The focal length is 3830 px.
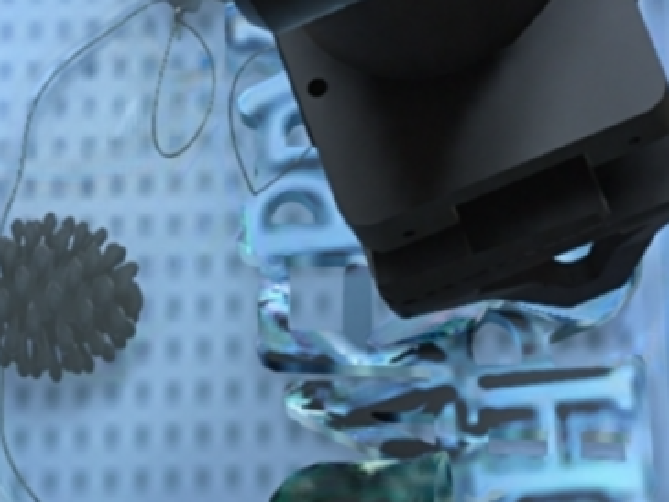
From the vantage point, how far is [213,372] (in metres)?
0.946

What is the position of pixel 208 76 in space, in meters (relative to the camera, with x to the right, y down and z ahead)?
(-0.033, -0.045, 0.988)

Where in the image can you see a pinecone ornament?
[39,286]

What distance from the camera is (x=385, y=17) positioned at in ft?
2.259

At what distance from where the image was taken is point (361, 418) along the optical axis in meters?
0.931

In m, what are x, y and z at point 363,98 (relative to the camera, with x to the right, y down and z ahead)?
(0.005, -0.028, 0.714)

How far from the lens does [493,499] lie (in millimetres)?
925

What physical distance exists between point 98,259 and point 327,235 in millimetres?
66

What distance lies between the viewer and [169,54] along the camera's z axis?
99.2 centimetres

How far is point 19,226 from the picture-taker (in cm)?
93.2

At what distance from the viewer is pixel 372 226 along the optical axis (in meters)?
0.704

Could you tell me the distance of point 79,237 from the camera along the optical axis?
3.040 feet

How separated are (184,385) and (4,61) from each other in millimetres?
107
